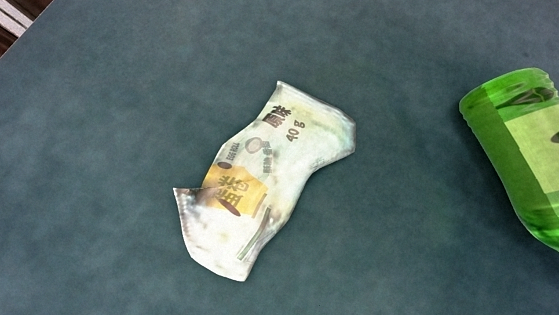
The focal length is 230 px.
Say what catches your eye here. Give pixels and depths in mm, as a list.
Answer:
- white snack bag (260, 175): 216 mm

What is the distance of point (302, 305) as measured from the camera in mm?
209

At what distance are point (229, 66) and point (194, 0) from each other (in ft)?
0.336

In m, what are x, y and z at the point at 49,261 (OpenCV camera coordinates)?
(-0.218, 0.098, 0.212)

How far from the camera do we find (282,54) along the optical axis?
0.264 meters

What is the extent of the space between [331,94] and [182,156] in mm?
176

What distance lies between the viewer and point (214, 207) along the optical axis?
21.1 centimetres

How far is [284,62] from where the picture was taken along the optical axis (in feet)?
0.859

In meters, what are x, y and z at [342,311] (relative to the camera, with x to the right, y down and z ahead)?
(0.057, 0.141, 0.208)

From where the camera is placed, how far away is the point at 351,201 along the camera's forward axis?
0.230 meters

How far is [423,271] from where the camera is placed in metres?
0.217

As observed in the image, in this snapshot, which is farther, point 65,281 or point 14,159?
point 14,159

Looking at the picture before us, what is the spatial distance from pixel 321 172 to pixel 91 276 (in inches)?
9.52

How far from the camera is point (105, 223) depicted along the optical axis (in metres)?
0.221

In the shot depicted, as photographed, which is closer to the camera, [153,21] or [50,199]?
[50,199]

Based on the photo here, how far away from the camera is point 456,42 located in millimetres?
272

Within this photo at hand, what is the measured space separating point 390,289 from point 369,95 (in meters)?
0.198
